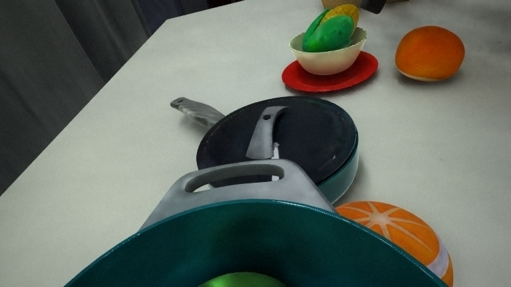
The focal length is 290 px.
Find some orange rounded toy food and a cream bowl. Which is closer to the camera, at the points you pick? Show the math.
Orange rounded toy food: pixel (427, 45), depth ≈ 24.4 cm
Cream bowl: pixel (348, 56), depth ≈ 28.4 cm
Comparison: 24.4 < 28.4
Answer: orange rounded toy food
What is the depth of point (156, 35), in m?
0.674
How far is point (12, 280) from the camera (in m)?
0.194
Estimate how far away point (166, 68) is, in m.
0.468
